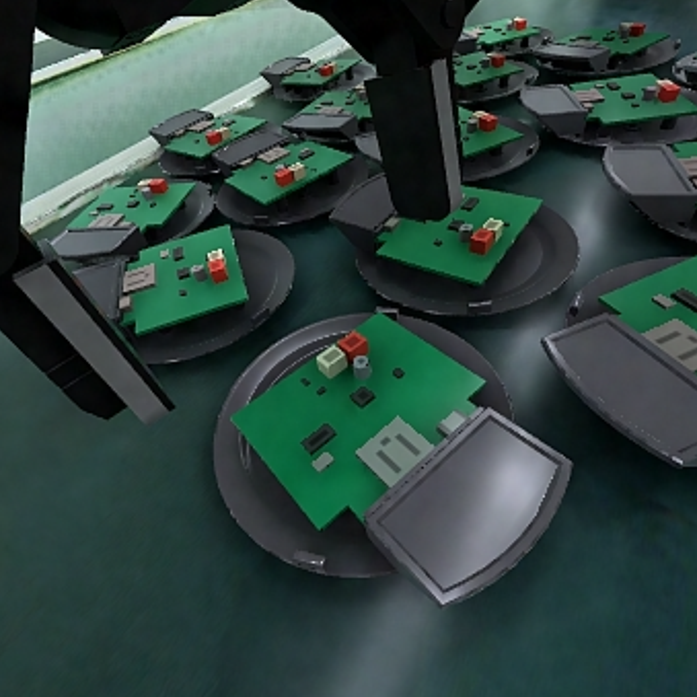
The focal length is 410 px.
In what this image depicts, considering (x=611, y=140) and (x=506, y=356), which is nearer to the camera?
(x=506, y=356)

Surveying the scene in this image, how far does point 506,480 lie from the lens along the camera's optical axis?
0.309 ft

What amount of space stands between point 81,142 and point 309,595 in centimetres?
44.6

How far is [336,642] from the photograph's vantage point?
0.09m

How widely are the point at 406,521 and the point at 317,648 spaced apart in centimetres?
3.5

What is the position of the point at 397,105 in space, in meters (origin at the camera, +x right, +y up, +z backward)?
(0.012, 0.061, -0.106)

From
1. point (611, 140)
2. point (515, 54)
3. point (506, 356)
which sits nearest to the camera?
point (506, 356)

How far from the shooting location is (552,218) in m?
0.18

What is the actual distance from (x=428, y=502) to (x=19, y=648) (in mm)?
107

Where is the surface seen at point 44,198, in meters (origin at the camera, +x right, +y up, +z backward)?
(-0.209, 0.101, -0.277)

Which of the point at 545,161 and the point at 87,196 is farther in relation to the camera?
the point at 87,196

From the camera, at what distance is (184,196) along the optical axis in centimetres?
22.7

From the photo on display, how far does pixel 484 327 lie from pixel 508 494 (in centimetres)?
7.3

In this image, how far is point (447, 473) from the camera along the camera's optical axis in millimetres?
98

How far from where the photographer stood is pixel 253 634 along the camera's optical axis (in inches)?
3.74

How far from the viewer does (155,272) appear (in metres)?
0.18

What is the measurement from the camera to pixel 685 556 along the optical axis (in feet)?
0.32
